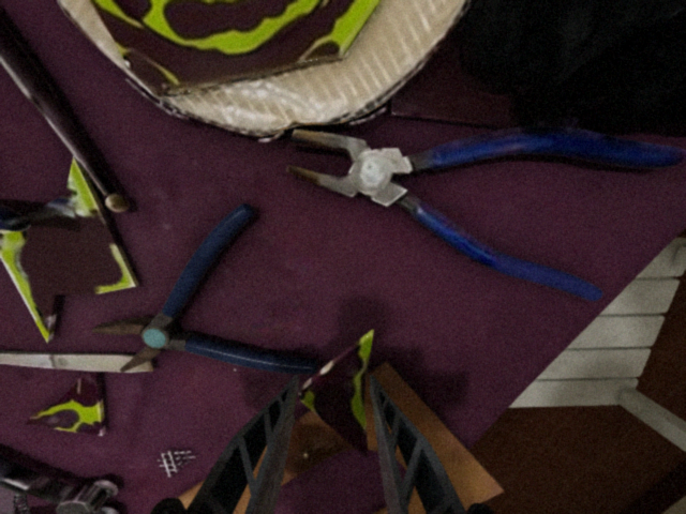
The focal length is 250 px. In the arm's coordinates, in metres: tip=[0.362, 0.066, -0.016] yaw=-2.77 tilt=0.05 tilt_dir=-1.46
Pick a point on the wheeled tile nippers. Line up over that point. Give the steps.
Wheeled tile nippers: pixel (12, 478)
Spot straight below the gripper: (336, 338)
Gap right in the picture ≈ -0.238 m
Gap up in the picture ≈ -0.107 m
Picture right, in the arm's axes = (cos(yaw), sin(yaw)) = (cos(-2.77), sin(-2.77)) = (-0.932, -0.363)
Picture up, in the arm's axes = (-sin(yaw), cos(yaw)) = (0.363, -0.932)
Move = gap right × picture right + gap up × picture up = -0.238 × (-0.932, -0.363) + (-0.107) × (0.363, -0.932) = (0.183, 0.186) m
Goal = tip + move = (0.362, 0.066) + (0.183, 0.186) = (0.545, 0.252) m
Distance to move = √(0.183² + 0.186²) = 0.261 m
Lined up before the move (within 0.02 m)? 0.261 ≥ 0.02, so no
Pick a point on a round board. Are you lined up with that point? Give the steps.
Round board: pixel (367, 67)
Spot straight below the gripper: (336, 338)
Gap right in the picture ≈ 0.015 m
Gap up in the picture ≈ 0.149 m
Picture right, in the arm's axes = (cos(yaw), sin(yaw)) = (cos(-2.77), sin(-2.77)) = (-0.932, -0.363)
Picture up, in the arm's axes = (-sin(yaw), cos(yaw)) = (0.363, -0.932)
Move = gap right × picture right + gap up × picture up = 0.015 × (-0.932, -0.363) + 0.149 × (0.363, -0.932) = (0.040, -0.144) m
Goal = tip + move = (0.362, 0.066) + (0.040, -0.144) = (0.402, -0.078) m
Distance to move = √(0.040² + (-0.144)²) = 0.149 m
Lined up (within 0.02 m)? 0.149 ≥ 0.02, so no
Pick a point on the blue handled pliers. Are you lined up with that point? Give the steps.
Blue handled pliers: pixel (381, 166)
Spot straight below the gripper: (336, 338)
Gap right in the picture ≈ 0.023 m
Gap up in the picture ≈ 0.108 m
Picture right, in the arm's axes = (cos(yaw), sin(yaw)) = (cos(-2.77), sin(-2.77)) = (-0.932, -0.363)
Picture up, in the arm's axes = (-sin(yaw), cos(yaw)) = (0.363, -0.932)
Move = gap right × picture right + gap up × picture up = 0.023 × (-0.932, -0.363) + 0.108 × (0.363, -0.932) = (0.018, -0.109) m
Goal = tip + move = (0.362, 0.066) + (0.018, -0.109) = (0.380, -0.043) m
Distance to move = √(0.018² + (-0.109)²) = 0.110 m
Lined up (within 0.02 m)? 0.110 ≥ 0.02, so no
